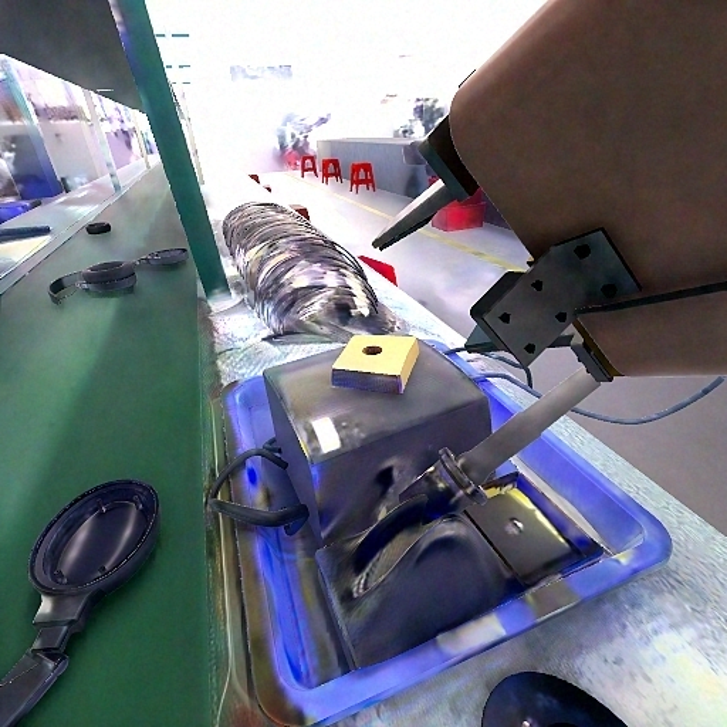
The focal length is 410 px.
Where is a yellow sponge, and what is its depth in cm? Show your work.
Pixel: (375, 365)
Opposite edges: (338, 358), (412, 366)
Apparent span = √((412 - 338)² + (366 - 358)²) = 74 px
Real span ≈ 6.1 cm
Depth = focal length · real span / apparent span = 410 · 6.1 / 74 = 33.8 cm
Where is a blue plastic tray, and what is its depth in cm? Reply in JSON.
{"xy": [313, 660], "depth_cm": 25.8}
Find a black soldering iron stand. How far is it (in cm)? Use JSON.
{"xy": [375, 594], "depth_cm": 24.1}
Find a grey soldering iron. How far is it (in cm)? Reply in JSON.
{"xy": [482, 455], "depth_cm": 27.0}
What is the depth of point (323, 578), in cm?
27.5
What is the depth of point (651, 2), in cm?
8.8
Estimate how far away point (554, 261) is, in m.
0.15
